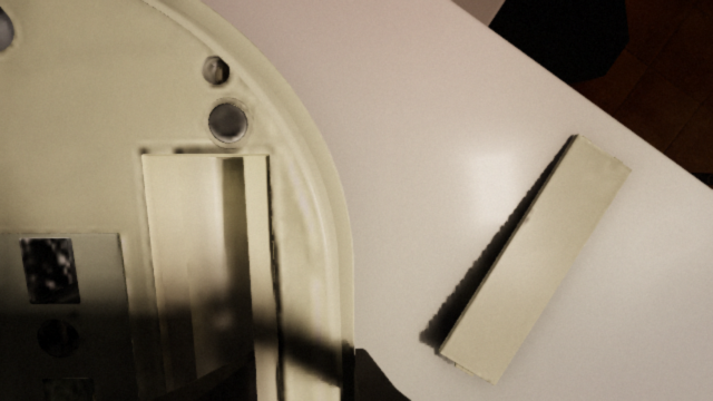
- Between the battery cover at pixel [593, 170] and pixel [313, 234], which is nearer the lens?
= pixel [313, 234]
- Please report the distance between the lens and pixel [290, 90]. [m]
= 0.079
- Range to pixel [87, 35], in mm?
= 70
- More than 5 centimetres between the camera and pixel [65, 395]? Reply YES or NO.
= YES.
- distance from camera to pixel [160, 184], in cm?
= 7.8
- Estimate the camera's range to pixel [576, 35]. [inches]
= 27.5
